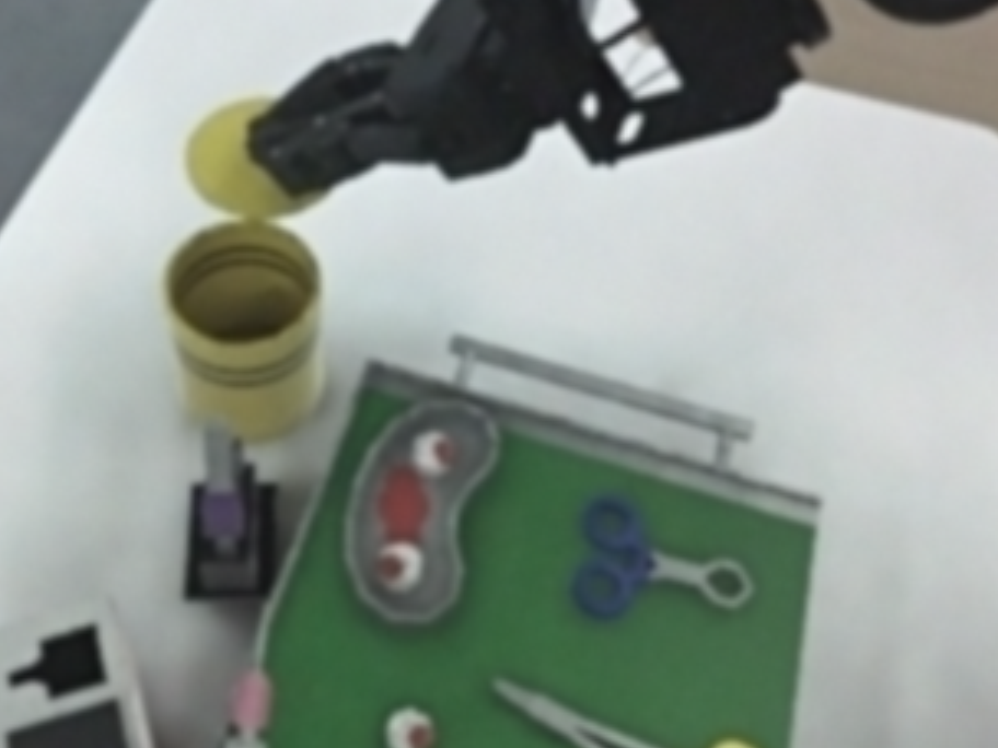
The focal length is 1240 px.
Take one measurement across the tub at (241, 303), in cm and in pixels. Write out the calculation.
Real span ≈ 7.9 cm
Opposite edges: (171, 332), (321, 332)
Apparent span = 321 - 171 = 150 px
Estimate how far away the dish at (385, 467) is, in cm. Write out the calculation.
Real span ≈ 12.0 cm
Opposite edges: (382, 626), (445, 400)
Apparent span = √((445 - 382)² + (626 - 400)²) = 235 px
Depth = focal length × real span / apparent span = 1240 × 12.0 / 235 = 63.3 cm
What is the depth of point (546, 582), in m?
0.593
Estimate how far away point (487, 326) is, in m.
0.766
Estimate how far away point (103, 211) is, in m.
0.813
